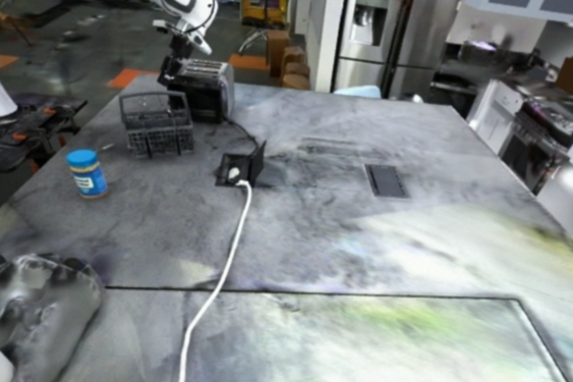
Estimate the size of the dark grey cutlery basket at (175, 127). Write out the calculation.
Physical size: about 22.7 cm
Opposite edges: (153, 90), (162, 157)
Size in the image = sqrt((162 - 153)^2 + (157 - 90)^2) = 68 px
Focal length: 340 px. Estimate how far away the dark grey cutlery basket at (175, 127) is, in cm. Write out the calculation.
Distance from the camera = focal length * physical size / size in the image = 340 * 22.7 / 68 = 113.5 cm
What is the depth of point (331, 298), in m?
0.865
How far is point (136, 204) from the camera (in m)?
1.041
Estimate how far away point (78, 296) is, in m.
0.713
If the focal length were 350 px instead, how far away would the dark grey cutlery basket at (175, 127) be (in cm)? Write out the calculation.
Distance from the camera = focal length * physical size / size in the image = 350 * 22.7 / 68 = 116.8 cm
